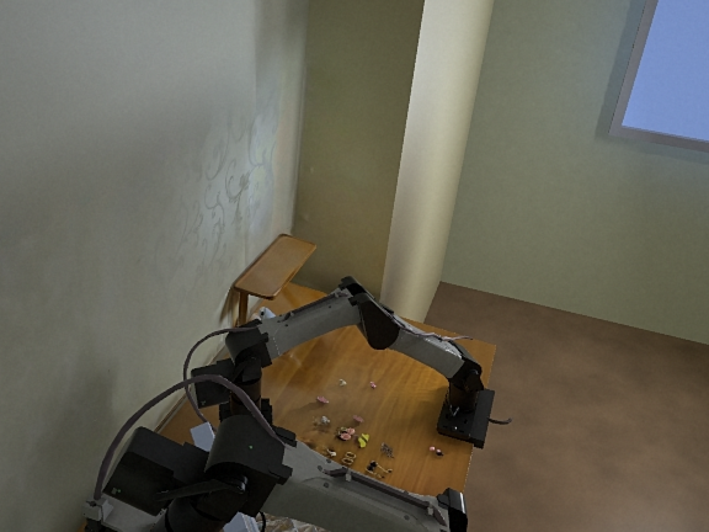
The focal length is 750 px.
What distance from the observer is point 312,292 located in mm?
2011

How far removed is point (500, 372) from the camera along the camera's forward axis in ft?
10.128

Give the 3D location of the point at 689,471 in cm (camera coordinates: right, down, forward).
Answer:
(117.7, 72.1, 269.8)

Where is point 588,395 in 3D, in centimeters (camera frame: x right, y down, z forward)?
(92.5, 51.4, 301.8)

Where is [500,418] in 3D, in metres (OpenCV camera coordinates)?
(0.542, 0.567, 2.831)

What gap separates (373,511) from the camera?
71.4 centimetres

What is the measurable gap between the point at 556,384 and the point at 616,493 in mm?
580

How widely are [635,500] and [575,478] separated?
19.7cm

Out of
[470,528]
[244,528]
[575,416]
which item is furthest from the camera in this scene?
[575,416]

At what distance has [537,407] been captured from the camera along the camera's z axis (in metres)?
2.916

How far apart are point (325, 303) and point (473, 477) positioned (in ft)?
4.640

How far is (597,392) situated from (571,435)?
32.9 centimetres

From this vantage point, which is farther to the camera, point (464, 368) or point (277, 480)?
point (464, 368)

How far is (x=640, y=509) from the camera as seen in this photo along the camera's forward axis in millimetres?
2505

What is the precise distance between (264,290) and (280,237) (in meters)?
0.277

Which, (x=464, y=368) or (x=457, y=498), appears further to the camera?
(x=464, y=368)

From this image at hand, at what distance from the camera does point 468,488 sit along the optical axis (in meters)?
2.492

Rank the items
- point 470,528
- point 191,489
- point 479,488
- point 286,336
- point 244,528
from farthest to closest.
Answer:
point 479,488 > point 470,528 > point 286,336 > point 244,528 > point 191,489

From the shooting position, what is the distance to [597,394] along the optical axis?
119.37 inches

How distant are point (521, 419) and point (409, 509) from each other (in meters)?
2.208

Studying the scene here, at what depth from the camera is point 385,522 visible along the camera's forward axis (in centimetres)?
71.8

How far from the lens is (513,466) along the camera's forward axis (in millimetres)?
2611

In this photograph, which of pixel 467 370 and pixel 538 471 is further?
pixel 538 471
